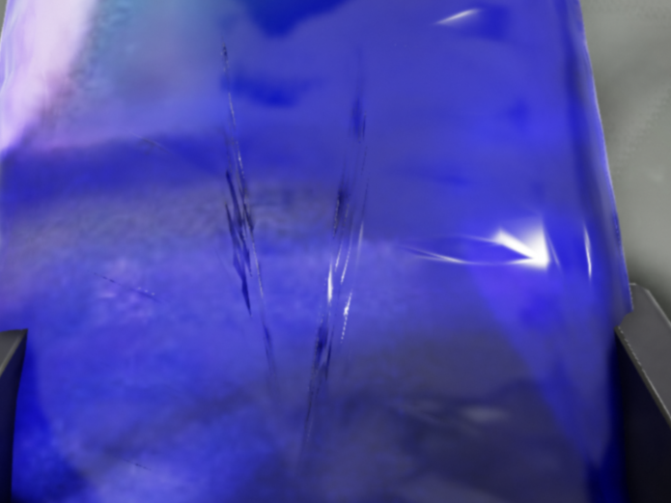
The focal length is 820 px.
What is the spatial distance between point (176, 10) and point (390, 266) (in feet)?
0.129

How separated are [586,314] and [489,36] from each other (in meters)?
0.034

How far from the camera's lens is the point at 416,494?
73 mm

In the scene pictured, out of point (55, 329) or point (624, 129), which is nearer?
point (55, 329)

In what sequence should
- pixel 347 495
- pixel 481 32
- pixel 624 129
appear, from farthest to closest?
pixel 624 129 > pixel 481 32 > pixel 347 495

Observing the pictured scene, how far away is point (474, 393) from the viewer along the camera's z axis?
0.251ft

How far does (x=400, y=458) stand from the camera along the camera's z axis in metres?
0.075

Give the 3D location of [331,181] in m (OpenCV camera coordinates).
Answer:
(0.000, -0.007, 0.085)

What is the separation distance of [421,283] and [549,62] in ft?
0.102

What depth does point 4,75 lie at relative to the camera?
94 millimetres

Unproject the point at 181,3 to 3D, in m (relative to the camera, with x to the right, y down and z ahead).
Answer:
(-0.018, -0.028, 0.094)

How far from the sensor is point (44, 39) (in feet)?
0.305

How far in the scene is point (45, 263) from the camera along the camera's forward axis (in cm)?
8.3

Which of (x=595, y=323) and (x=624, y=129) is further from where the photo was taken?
(x=624, y=129)

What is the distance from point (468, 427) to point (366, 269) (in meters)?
0.018

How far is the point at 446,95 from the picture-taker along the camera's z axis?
0.089m

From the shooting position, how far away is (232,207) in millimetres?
83

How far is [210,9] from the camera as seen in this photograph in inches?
3.67

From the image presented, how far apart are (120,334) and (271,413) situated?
17 mm

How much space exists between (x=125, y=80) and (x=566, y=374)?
56mm

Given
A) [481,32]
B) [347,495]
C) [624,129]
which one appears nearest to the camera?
[347,495]

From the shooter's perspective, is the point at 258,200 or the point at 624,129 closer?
the point at 258,200

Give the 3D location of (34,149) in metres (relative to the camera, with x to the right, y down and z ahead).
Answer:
(-0.033, -0.011, 0.088)
